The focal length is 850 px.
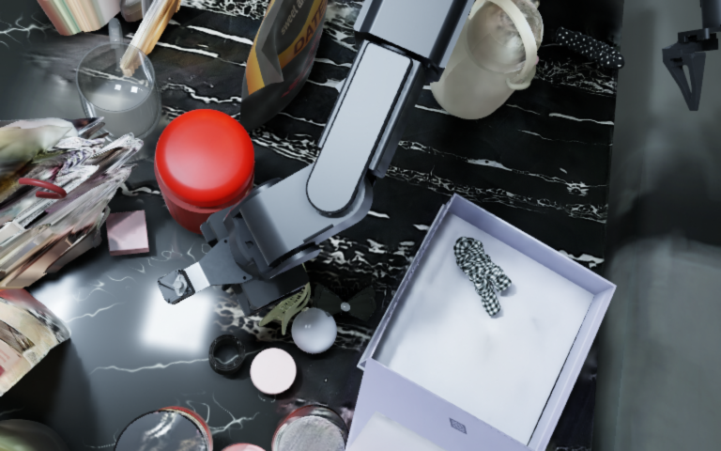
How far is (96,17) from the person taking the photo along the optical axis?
100.9 cm

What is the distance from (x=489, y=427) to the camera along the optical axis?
0.935 meters

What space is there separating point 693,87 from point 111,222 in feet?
2.406

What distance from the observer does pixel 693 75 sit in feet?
3.475

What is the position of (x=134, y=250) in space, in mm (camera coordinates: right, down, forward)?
(-256, 28, 958)

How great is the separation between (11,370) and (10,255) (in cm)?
14.1

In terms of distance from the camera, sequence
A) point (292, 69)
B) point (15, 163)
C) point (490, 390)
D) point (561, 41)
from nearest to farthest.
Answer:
point (15, 163), point (292, 69), point (490, 390), point (561, 41)

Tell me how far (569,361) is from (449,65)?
0.383 metres

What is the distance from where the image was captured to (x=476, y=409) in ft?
3.270

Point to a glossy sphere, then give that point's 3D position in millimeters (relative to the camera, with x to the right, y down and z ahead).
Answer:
(313,338), at (-53, 127, 948)

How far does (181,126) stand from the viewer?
86.8 cm

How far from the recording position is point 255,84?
883 millimetres

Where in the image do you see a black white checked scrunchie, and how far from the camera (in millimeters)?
(472, 253), 1014 millimeters

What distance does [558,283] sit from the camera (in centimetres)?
105.4

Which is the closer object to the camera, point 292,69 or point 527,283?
point 292,69

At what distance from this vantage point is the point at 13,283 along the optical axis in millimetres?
876

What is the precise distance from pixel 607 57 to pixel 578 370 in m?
0.425

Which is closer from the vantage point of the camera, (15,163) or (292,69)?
(15,163)

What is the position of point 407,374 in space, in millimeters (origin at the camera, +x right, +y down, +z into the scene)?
(56, 175, 993)
